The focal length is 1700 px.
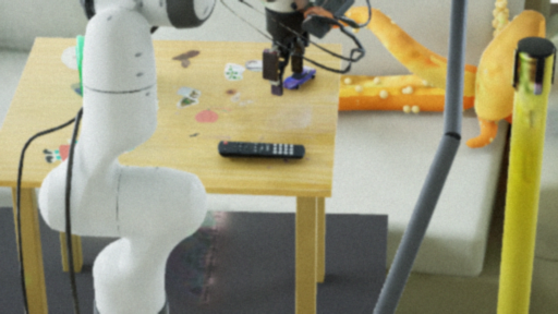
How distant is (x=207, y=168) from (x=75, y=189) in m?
0.465

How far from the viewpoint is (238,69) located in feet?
10.692

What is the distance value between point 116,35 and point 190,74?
2.559ft

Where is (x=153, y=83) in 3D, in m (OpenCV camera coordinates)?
(-0.186, -0.109, 2.520)

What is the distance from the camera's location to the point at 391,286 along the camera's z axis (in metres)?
2.556

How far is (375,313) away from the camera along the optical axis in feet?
8.398

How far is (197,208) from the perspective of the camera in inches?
101.04

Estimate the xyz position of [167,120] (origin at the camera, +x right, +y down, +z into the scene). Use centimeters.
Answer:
(-20.4, -6.7, 310.9)

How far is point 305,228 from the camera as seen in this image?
120.27 inches

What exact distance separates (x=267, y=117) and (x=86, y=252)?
0.710 meters

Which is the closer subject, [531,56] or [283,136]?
[283,136]

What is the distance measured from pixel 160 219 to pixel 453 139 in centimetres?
45.7

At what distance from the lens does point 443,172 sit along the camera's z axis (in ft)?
8.419

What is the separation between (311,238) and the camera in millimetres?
3066

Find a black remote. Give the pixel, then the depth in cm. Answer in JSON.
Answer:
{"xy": [251, 151], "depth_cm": 299.3}

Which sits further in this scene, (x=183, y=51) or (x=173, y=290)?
(x=173, y=290)

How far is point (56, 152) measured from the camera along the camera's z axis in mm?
3024
